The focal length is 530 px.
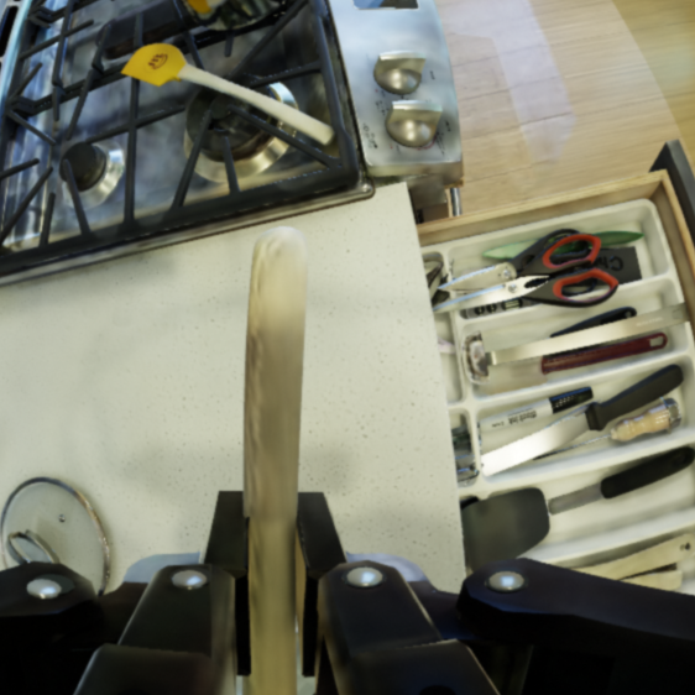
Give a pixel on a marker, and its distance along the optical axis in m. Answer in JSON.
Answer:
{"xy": [520, 418], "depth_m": 0.595}

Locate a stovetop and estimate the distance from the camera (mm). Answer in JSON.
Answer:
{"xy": [266, 193], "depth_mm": 508}

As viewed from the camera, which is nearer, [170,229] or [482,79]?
[170,229]

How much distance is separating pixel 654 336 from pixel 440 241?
0.292 metres

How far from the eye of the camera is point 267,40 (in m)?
0.541

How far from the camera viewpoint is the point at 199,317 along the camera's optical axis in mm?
547

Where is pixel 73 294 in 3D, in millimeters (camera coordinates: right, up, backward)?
(-334, 56, -590)

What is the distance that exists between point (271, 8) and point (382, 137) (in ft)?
0.721

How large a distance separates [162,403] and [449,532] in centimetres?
31.6

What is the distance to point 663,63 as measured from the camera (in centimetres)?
134.9

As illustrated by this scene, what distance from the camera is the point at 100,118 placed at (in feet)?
2.200

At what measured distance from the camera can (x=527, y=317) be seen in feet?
1.977

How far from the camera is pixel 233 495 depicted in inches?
4.16

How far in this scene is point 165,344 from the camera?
55.1cm

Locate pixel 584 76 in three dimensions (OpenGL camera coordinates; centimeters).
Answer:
(77.9, 79.5, -140.6)

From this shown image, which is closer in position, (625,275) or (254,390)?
(254,390)

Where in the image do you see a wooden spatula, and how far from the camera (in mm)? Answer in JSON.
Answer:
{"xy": [264, 395], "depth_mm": 96}

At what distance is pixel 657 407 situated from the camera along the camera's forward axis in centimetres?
55.2

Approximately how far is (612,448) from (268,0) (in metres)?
0.659

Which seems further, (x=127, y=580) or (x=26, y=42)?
(x=26, y=42)
